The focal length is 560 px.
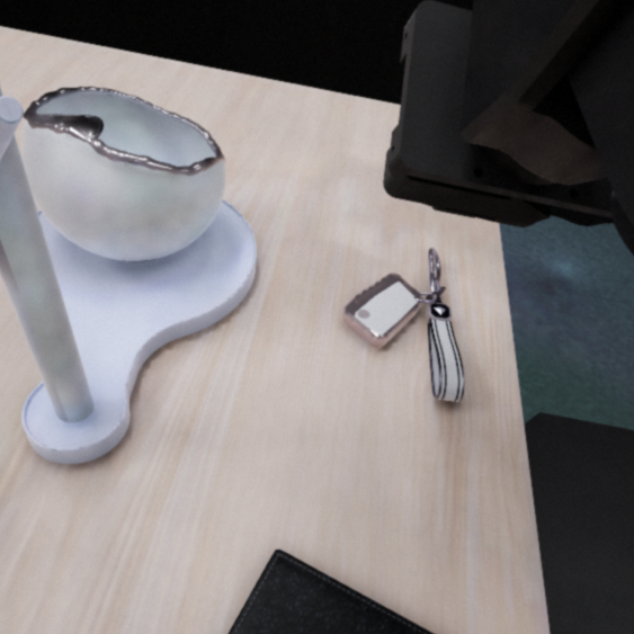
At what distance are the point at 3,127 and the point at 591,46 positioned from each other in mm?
152

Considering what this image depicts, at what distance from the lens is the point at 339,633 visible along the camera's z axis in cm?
25.9

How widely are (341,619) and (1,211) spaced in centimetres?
22.8

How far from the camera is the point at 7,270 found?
0.756 feet

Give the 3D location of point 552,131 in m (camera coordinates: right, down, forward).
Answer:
(0.069, -0.055, 0.167)

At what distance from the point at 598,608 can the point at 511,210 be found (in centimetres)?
59.6

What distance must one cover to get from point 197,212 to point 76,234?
0.251 feet

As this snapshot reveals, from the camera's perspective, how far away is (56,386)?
0.290 meters

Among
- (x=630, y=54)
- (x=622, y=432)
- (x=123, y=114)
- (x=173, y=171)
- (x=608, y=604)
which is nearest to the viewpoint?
(x=630, y=54)

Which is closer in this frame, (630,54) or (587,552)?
(630,54)

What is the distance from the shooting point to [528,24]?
0.151 metres

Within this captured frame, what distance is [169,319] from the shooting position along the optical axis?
37.6 cm

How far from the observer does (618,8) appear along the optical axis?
5.07 inches

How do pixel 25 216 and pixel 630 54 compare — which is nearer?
pixel 630 54

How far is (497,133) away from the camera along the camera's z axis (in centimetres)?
17.7

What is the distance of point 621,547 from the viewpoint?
0.682 m

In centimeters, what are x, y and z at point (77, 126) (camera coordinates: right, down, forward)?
(-13.8, -10.9, 33.0)
